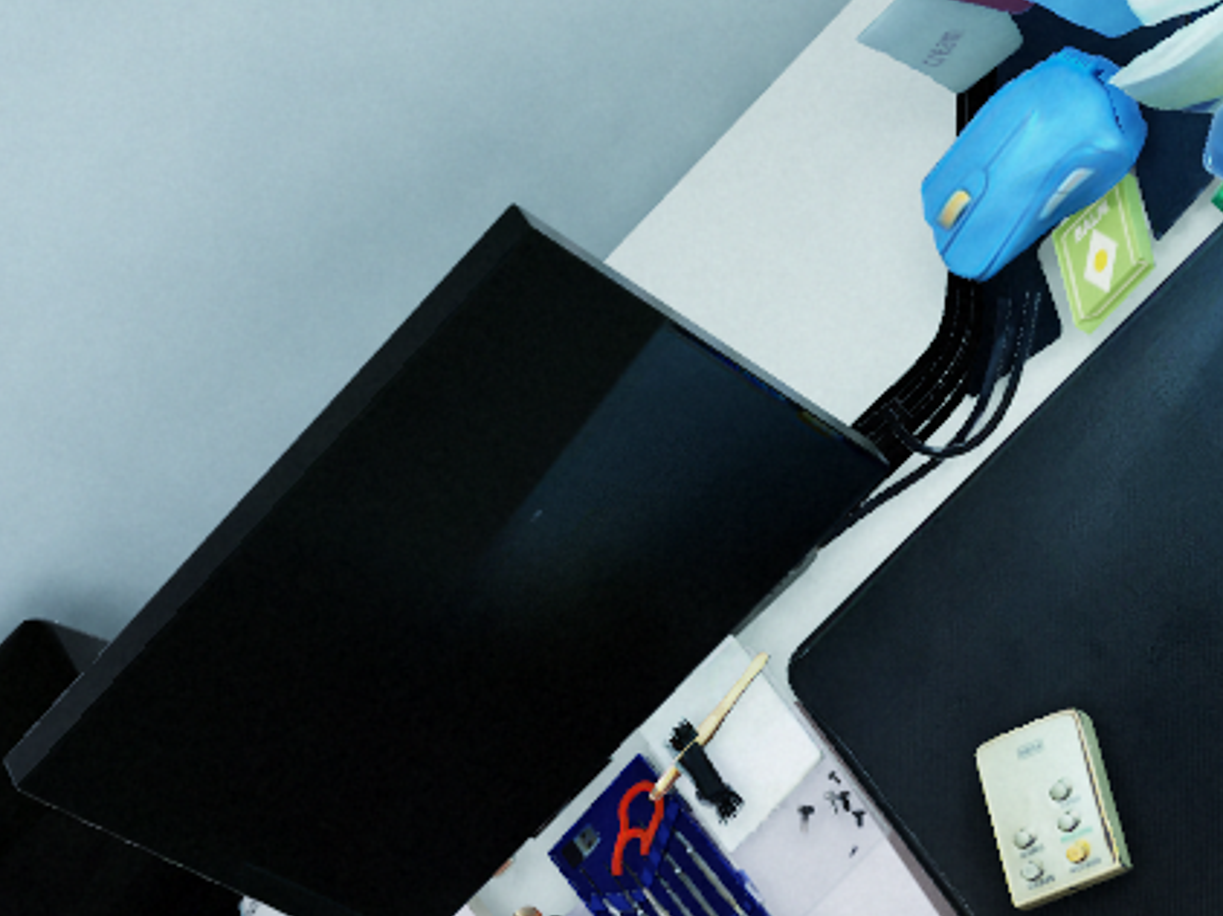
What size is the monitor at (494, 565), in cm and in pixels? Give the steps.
Actual size ≈ 33.3 cm
Edge pixels: (209, 879), (707, 333)
Size in pixels = √((707 - 209)² + (879 - 333)²) = 739 px
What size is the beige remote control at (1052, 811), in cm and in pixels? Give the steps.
Actual size ≈ 7.9 cm
Edge pixels: (1029, 725), (1074, 892)
Size in pixels = √((1074 - 1029)² + (892 - 725)²) = 173 px
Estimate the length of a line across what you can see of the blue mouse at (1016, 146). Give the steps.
Actual size ≈ 6.4 cm
Edge pixels: (985, 102), (1067, 217)
Size in pixels = √((1067 - 985)² + (217 - 102)²) = 141 px
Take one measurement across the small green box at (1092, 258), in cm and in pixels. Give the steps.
Actual size ≈ 4.1 cm
Edge pixels: (1061, 266), (1150, 244)
Size in pixels = √((1150 - 1061)² + (266 - 244)²) = 92 px
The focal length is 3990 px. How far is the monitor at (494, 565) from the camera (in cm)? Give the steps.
Depth = focal length · actual size / size in pixels = 3990 · 33.3 / 739 = 179.8 cm
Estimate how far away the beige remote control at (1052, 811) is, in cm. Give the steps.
Depth = focal length · actual size / size in pixels = 3990 · 7.9 / 173 = 182.2 cm
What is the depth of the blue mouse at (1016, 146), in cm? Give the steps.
Depth = focal length · actual size / size in pixels = 3990 · 6.4 / 141 = 181.1 cm
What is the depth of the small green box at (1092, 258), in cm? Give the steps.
Depth = focal length · actual size / size in pixels = 3990 · 4.1 / 92 = 177.8 cm
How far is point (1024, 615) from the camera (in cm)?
178.4
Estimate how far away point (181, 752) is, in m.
1.730
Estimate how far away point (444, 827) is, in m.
1.818
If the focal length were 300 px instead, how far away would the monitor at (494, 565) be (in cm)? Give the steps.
Depth = focal length · actual size / size in pixels = 300 · 33.3 / 739 = 13.5 cm
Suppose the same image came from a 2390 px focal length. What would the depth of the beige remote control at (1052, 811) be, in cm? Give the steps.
Depth = focal length · actual size / size in pixels = 2390 · 7.9 / 173 = 109.1 cm
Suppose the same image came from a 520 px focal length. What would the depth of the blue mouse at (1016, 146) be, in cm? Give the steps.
Depth = focal length · actual size / size in pixels = 520 · 6.4 / 141 = 23.6 cm
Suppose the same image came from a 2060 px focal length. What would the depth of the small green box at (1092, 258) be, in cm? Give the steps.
Depth = focal length · actual size / size in pixels = 2060 · 4.1 / 92 = 91.8 cm
